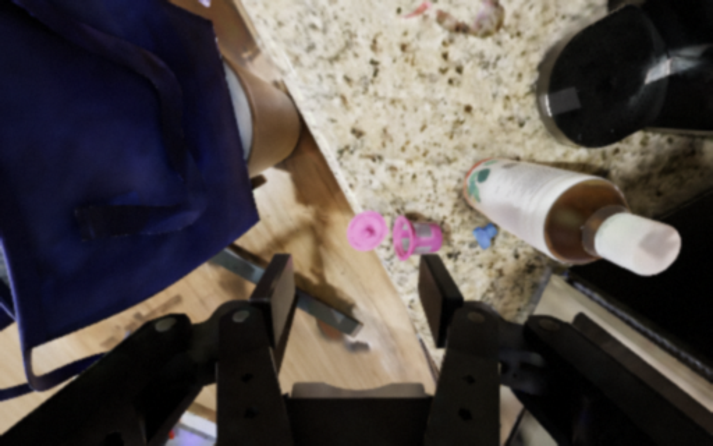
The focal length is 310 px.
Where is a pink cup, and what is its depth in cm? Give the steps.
Pixel: (425, 233)
Edges: (392, 237), (442, 237)
Apparent size = 442 − 392 = 50 px
True size ≈ 6.0 cm
Distance = focal length × true size ÷ apparent size = 310 × 6.0 ÷ 50 = 37.2 cm
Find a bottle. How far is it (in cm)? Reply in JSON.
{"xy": [506, 188], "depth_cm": 27.2}
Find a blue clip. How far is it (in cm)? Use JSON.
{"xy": [485, 232], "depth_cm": 37.4}
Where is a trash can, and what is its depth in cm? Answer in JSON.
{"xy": [270, 130], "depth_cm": 66.8}
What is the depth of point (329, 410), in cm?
6.3
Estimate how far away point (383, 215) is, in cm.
37.4
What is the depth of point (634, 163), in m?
0.368
